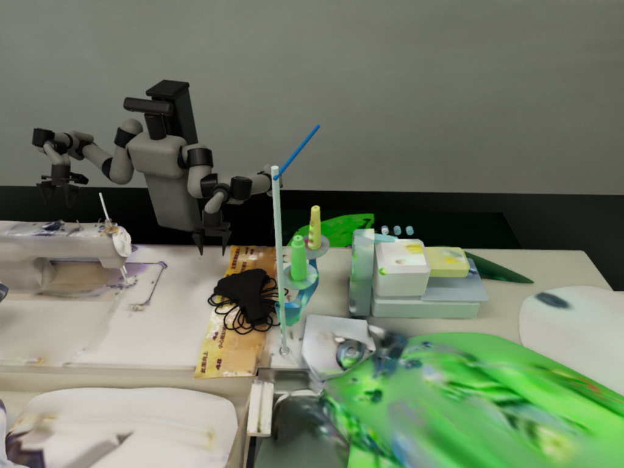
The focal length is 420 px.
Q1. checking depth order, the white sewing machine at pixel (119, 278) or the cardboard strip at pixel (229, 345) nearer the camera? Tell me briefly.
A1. The cardboard strip.

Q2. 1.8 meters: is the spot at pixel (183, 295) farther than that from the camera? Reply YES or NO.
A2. NO.

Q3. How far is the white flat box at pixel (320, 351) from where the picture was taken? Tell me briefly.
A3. Maybe 1.20 meters.

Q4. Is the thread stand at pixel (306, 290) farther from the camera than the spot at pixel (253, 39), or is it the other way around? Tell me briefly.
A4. The spot at pixel (253, 39) sits farther back.

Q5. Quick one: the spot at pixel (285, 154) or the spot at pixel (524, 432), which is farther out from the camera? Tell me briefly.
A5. The spot at pixel (285, 154), by depth.

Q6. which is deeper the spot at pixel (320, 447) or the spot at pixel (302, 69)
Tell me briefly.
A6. My answer is the spot at pixel (302, 69).

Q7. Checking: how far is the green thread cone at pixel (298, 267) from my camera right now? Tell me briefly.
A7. It's about 1.14 meters away.

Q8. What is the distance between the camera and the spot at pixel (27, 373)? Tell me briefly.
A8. Roughly 1.22 meters from the viewpoint.

